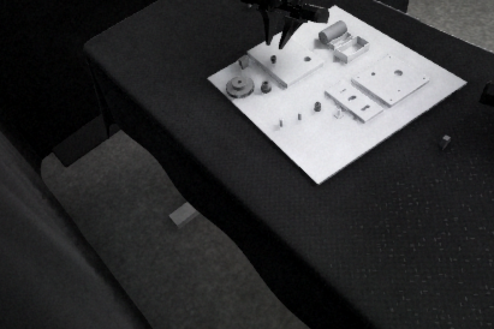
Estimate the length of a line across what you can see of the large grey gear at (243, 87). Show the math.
Physical span: about 6.3 cm
Endpoints: (226, 87), (254, 87)
Span in the image = 254 - 226 = 28 px
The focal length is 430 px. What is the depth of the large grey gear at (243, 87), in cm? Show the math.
Distance from the camera = focal length * physical span / span in the image = 430 * 6.3 / 28 = 96.8 cm
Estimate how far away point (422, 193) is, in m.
0.728
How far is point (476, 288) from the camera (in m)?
0.624
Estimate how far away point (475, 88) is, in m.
0.848
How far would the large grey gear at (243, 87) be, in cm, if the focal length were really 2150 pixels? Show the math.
Distance from the camera = focal length * physical span / span in the image = 2150 * 6.3 / 28 = 483.8 cm
